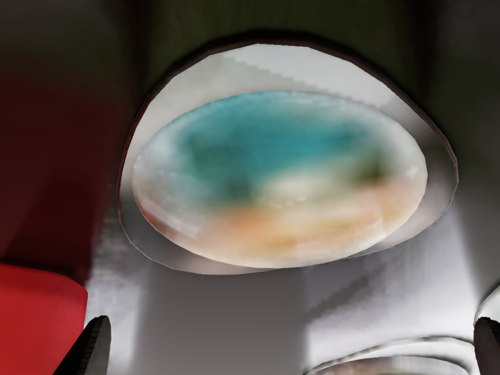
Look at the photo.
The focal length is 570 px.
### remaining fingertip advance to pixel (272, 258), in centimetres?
2.4 cm in the pointing direction.

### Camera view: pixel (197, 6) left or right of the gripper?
Pixel (197, 6)? left.

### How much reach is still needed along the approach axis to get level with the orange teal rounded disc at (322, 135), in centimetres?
That'd be 1.4 cm.

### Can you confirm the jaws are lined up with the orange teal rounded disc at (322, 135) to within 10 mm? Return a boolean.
false

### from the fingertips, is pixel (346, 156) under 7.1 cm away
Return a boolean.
true

